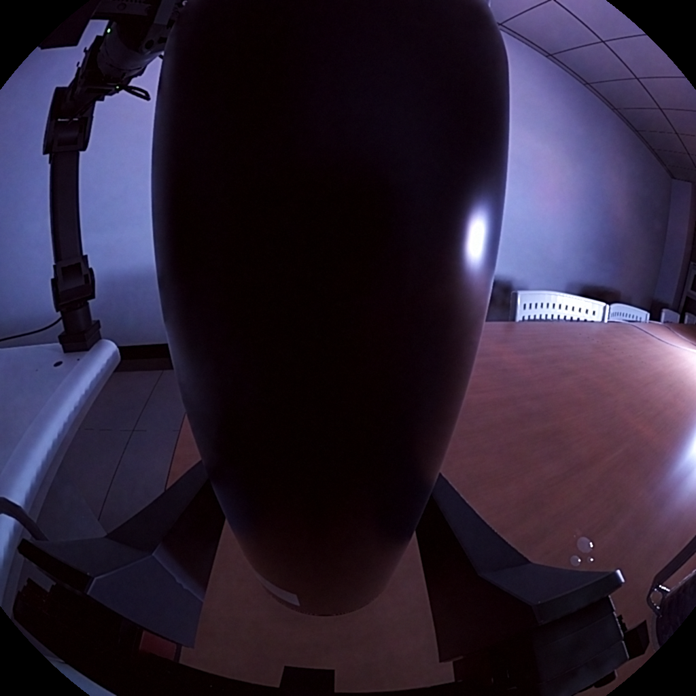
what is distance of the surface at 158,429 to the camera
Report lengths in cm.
120.9
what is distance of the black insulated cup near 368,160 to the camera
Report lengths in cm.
2.4
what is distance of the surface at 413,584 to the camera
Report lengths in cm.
14.6
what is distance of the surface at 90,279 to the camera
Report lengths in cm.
35.4
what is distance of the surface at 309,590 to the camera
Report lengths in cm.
6.7
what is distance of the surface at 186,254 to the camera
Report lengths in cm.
3.0
